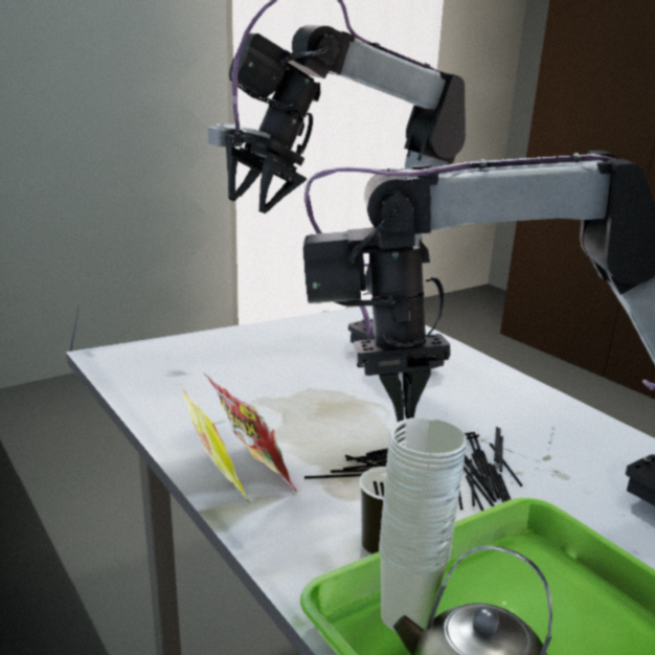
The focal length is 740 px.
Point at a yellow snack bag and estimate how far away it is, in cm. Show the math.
Pixel: (212, 435)
Edge pixels: (184, 390), (236, 488)
Size in pixels = √((236 - 184)² + (488 - 390)²) = 111 px
Real size ≈ 15.0 cm
Depth = focal length · real size / size in pixels = 740 · 15.0 / 111 = 100.0 cm
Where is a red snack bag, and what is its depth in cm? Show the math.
Pixel: (256, 446)
Edge pixels: (209, 376), (289, 475)
Size in pixels = √((289 - 209)² + (475 - 376)²) = 127 px
Real size ≈ 17.4 cm
Depth = focal length · real size / size in pixels = 740 · 17.4 / 127 = 101.4 cm
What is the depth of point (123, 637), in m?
1.754
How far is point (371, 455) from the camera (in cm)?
108.9
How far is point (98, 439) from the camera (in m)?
2.575
